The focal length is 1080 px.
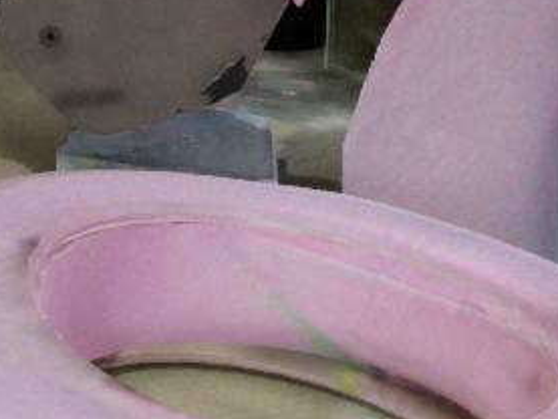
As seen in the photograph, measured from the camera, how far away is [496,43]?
19.5cm

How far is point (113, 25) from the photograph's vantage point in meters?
0.202

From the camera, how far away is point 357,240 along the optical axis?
0.550ft

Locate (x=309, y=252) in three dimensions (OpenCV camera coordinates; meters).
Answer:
(0.005, 0.007, 0.174)

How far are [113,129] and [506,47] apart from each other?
0.255 feet

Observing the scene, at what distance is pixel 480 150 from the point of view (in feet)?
0.669

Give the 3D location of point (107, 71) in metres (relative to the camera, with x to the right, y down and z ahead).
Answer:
(-0.033, -0.026, 0.207)

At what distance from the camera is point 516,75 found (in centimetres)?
19.8

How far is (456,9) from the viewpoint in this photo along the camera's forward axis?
19.3cm

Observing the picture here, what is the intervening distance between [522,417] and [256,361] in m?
0.044

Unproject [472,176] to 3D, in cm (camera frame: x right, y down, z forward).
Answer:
(3.7, -0.6, 20.5)

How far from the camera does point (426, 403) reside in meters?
0.170

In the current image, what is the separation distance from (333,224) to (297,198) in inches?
0.45

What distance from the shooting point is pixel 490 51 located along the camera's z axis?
0.196 metres

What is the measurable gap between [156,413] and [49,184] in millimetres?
67

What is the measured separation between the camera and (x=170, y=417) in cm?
11.3

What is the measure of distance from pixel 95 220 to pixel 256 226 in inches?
1.01
